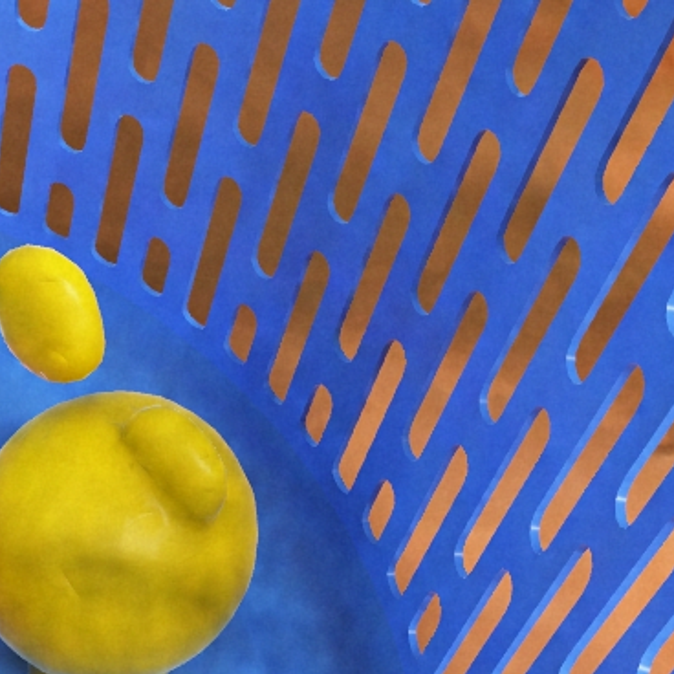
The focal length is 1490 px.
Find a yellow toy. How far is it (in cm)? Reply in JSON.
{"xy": [66, 515], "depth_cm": 26.9}
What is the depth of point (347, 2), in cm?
58.4
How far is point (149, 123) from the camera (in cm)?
36.9
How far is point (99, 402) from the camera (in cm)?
28.7
